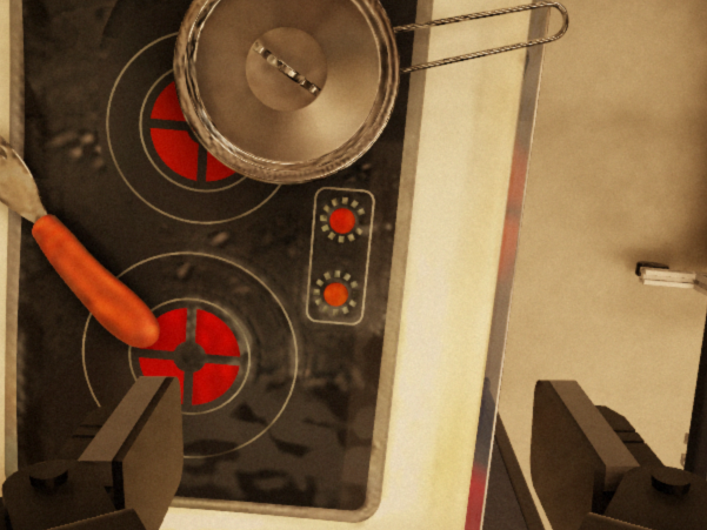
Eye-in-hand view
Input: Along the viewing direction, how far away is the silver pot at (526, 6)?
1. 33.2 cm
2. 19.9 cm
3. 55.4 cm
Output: 1
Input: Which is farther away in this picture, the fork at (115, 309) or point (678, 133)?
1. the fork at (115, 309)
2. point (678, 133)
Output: 2
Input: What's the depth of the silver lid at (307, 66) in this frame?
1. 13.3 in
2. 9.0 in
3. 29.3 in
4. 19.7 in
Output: 1
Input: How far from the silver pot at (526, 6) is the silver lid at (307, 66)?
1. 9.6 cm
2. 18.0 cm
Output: 1
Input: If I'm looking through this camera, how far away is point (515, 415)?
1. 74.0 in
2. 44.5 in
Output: 2
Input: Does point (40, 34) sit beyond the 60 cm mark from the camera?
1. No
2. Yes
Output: 1
